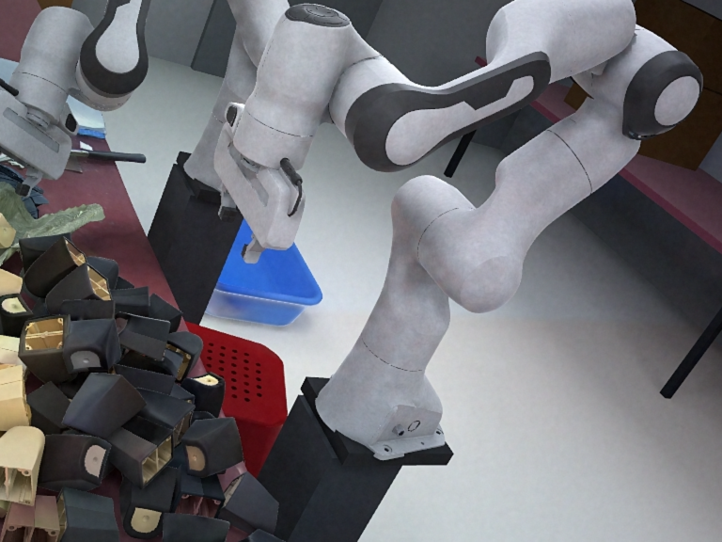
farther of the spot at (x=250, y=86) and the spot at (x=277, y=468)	the spot at (x=250, y=86)
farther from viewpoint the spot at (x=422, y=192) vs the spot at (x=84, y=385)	the spot at (x=422, y=192)
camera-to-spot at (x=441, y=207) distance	1.21 meters
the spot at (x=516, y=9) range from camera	1.05 meters
